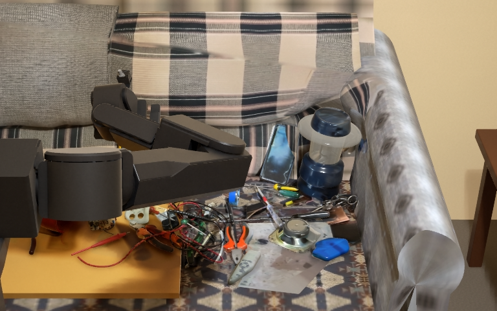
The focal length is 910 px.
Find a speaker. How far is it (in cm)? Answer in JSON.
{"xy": [292, 232], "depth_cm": 215.0}
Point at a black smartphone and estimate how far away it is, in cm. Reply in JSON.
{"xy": [279, 164], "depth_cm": 237.9}
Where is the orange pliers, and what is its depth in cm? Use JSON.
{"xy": [234, 254], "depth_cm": 211.6}
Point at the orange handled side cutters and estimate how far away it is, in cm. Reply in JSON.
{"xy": [141, 229], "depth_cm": 215.6}
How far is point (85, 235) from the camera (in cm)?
215.9
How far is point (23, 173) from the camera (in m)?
1.37
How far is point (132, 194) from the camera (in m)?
1.49
